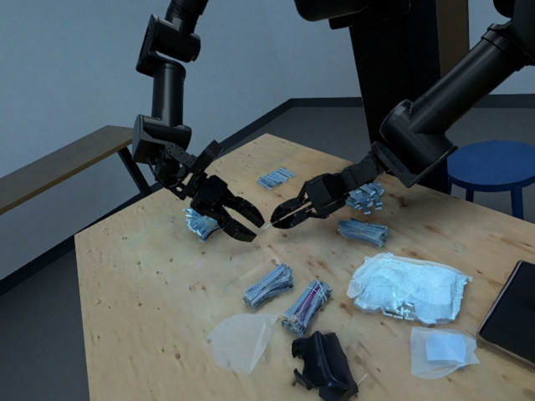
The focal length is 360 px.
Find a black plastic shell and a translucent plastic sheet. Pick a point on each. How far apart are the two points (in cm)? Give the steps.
Black plastic shell: at (325, 352), depth ~ 54.0 cm
Translucent plastic sheet: at (231, 341), depth ~ 61.3 cm
Offset across the image ~ 15.1 cm
Depth offset = 61.3 - 54.0 = 7.3 cm
Straight-line distance = sqrt(offset across the image**2 + depth offset**2) = sqrt(15.1**2 + 7.3**2) = 16.8 cm
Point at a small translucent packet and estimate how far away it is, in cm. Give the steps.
Position in the image: (435, 347)
Edge pixels: (445, 329), (445, 375)
Size in pixels = 375 - 329 = 46 px
Physical size ~ 6.1 cm
Depth = focal length * physical size / size in pixels = 360 * 6.1 / 46 = 47.7 cm
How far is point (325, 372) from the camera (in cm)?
51.7
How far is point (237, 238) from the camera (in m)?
0.80
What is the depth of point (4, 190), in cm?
205.5
